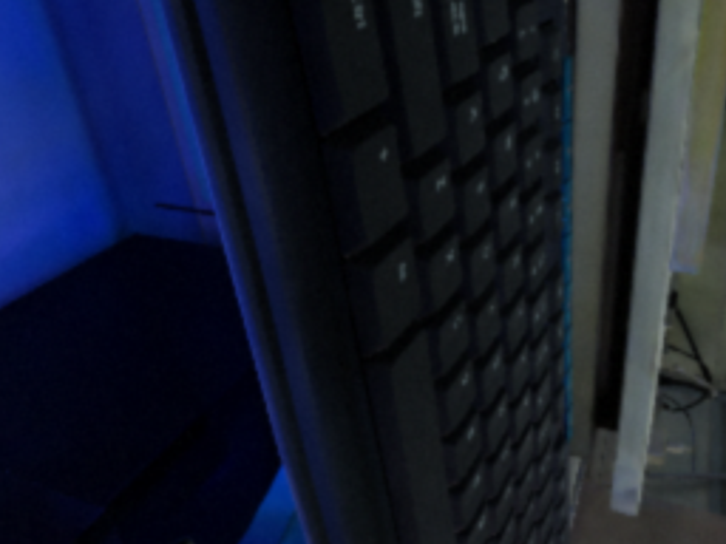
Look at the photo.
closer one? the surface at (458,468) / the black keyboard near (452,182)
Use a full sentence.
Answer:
Of the surface at (458,468) and the black keyboard near (452,182), the lower depth value goes to the black keyboard near (452,182).
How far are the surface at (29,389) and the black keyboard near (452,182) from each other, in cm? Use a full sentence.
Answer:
The vector from the surface at (29,389) to the black keyboard near (452,182) has a length of 68.6cm.
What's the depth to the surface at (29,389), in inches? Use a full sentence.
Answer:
The surface at (29,389) lies at roughly 28.1in from the camera.
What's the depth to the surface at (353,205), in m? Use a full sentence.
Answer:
Measured from the camera, the surface at (353,205) is 0.109m away.
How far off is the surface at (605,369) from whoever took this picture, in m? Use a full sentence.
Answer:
The camera is separated from the surface at (605,369) by 0.363m.
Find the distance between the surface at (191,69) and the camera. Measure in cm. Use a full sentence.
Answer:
The estimated depth of the surface at (191,69) from the camera is 9.2cm.
